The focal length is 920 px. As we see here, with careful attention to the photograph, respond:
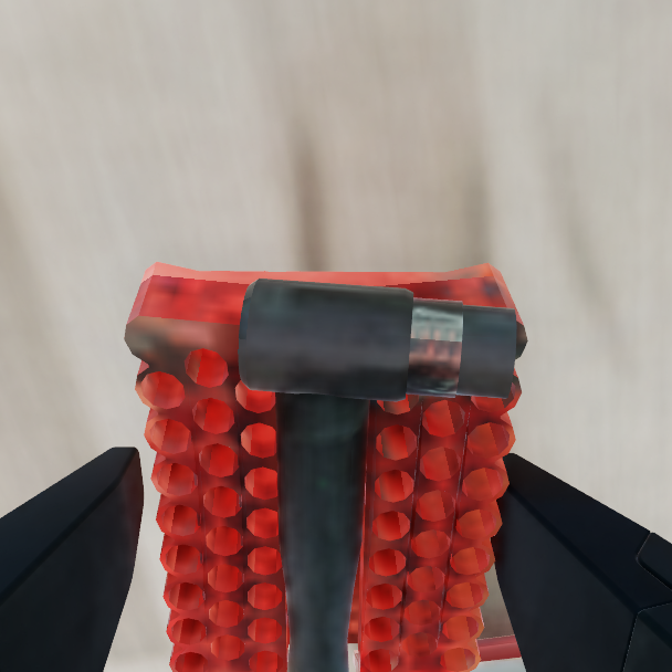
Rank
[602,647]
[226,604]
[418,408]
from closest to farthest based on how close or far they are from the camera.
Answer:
[602,647] < [418,408] < [226,604]

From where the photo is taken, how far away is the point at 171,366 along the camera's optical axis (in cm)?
11.5

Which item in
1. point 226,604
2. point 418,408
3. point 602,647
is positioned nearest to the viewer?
point 602,647

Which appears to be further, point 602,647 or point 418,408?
point 418,408

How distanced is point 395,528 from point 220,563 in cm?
2.6

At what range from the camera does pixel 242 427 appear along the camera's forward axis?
0.391ft

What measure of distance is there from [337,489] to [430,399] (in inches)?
0.64

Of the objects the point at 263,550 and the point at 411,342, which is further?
the point at 263,550

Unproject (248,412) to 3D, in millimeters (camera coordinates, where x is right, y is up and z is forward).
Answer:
(-11, -10, 118)

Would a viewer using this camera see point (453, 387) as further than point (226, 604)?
No

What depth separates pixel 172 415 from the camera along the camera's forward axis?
11.9 centimetres

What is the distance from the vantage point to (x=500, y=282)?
12.1cm

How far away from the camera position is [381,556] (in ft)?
0.447

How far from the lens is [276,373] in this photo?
4.04 inches

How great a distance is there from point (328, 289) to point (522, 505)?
39 millimetres

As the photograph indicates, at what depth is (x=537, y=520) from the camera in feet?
0.371

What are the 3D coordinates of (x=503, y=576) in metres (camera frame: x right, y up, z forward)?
(0.024, -0.034, 0.131)

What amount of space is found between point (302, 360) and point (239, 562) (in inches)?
1.72

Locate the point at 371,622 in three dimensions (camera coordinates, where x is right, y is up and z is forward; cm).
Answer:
(0.6, -4.6, 14.5)

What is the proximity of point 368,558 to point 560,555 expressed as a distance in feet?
0.111

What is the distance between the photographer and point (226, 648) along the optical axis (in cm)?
14.7

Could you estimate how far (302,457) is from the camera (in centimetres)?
11.1

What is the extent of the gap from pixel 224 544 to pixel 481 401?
43 millimetres
